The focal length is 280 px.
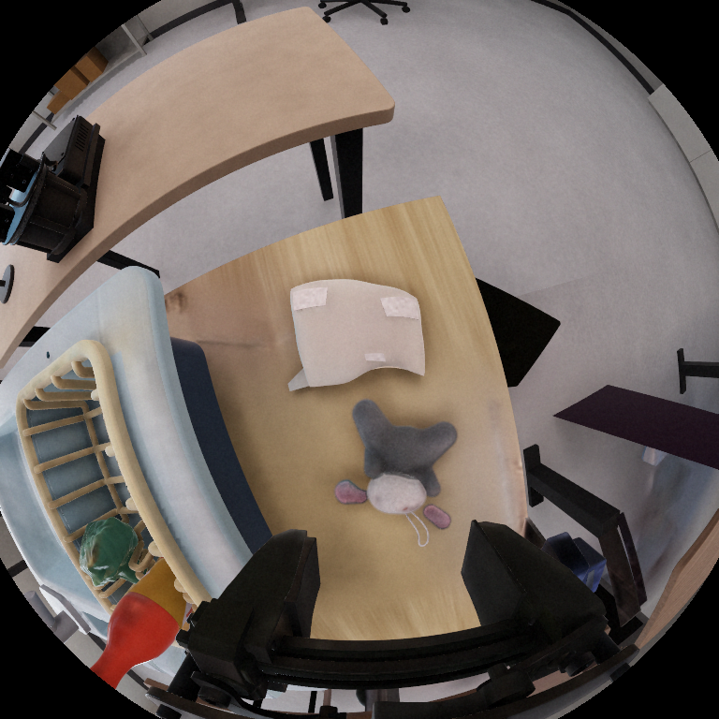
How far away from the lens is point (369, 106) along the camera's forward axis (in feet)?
0.647

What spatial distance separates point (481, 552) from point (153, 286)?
152mm

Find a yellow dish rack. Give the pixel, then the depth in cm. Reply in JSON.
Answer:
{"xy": [125, 451], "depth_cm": 8.2}

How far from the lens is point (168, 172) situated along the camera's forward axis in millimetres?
199

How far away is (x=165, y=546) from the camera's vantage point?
0.081 metres

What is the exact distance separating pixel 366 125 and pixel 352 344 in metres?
0.235

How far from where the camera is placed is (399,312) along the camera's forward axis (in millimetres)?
151

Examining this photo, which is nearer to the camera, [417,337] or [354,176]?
[417,337]

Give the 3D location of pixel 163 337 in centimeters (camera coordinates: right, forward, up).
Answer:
(-7.8, 9.4, 0.9)

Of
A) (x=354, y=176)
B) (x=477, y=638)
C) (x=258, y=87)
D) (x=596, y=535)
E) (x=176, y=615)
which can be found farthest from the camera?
(x=596, y=535)

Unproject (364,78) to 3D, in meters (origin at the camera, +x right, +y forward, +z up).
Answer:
(0.006, 0.197, 0.302)

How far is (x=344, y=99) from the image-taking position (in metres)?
0.197

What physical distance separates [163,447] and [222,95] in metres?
0.366

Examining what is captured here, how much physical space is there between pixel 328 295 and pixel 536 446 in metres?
1.017

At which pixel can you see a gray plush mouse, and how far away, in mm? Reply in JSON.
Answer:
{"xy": [415, 449], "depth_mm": 149}

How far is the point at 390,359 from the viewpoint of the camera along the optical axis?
15.3 cm

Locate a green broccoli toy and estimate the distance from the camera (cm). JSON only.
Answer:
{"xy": [119, 539], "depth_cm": 10.1}

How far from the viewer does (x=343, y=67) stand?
196mm

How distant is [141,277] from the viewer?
8.8cm

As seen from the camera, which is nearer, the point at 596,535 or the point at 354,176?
the point at 354,176
